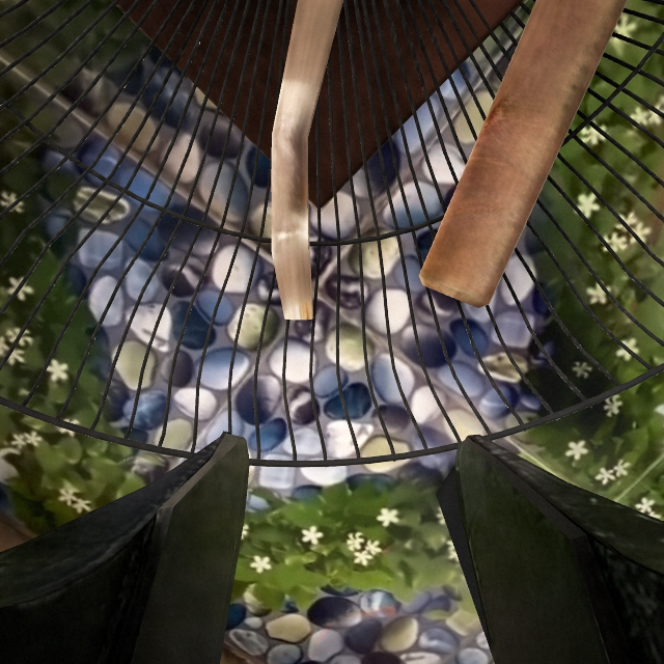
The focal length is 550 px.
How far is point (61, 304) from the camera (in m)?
0.512
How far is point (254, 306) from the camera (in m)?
0.515
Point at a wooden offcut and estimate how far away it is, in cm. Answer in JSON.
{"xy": [585, 28], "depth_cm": 19.2}
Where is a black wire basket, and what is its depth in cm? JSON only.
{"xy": [67, 157], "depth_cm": 22.7}
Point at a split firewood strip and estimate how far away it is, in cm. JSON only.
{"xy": [292, 130], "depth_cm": 20.2}
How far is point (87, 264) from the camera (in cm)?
50.1
